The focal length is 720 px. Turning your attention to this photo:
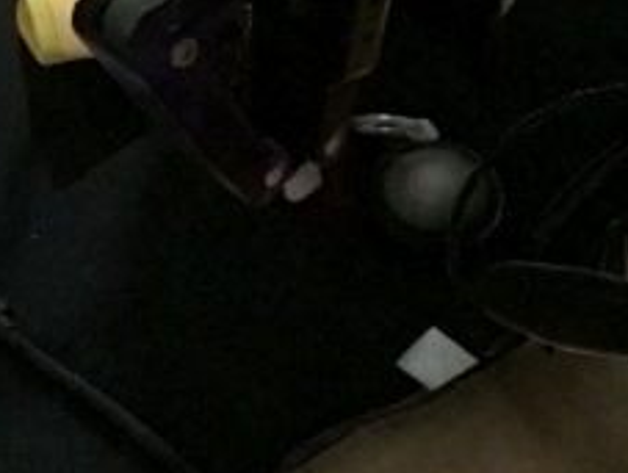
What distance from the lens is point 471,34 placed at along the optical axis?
0.21 meters

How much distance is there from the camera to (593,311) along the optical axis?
18.3 centimetres

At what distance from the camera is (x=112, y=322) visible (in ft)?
0.79

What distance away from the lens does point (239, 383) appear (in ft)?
0.74

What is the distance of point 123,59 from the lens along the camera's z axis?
121 mm

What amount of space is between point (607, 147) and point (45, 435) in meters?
0.20

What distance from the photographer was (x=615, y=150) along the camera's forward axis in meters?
0.25

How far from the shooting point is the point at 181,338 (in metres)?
0.24

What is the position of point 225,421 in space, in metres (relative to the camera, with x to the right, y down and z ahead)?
(-0.027, 0.053, 0.220)

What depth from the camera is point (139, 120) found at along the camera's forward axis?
0.29m

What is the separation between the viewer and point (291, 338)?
9.10 inches

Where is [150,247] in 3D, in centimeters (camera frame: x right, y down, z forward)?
(-5.9, 0.4, 25.6)

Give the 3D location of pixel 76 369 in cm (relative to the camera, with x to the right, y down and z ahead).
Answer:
(-7.8, 4.4, 23.4)
